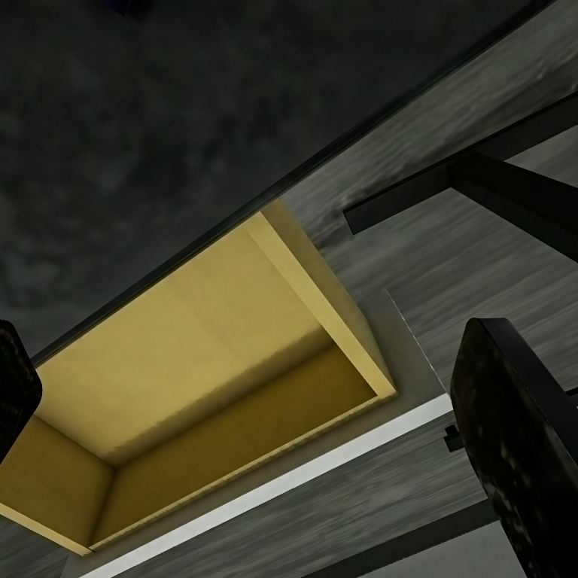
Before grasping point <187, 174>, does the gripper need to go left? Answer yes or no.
yes
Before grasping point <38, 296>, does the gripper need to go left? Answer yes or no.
yes
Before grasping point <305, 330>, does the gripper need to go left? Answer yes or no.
no
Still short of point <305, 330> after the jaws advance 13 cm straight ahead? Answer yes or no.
yes
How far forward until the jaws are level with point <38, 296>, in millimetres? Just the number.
54
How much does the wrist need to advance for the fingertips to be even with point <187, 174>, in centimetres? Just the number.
6.0
